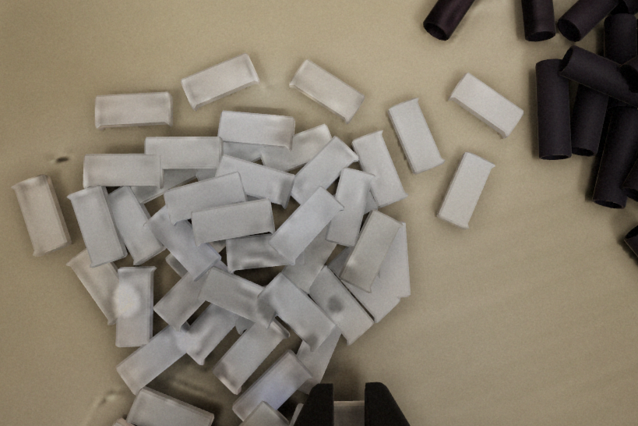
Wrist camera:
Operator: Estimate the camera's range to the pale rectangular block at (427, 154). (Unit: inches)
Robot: 5.1 in.
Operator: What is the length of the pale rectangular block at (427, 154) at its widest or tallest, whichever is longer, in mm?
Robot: 15 mm.
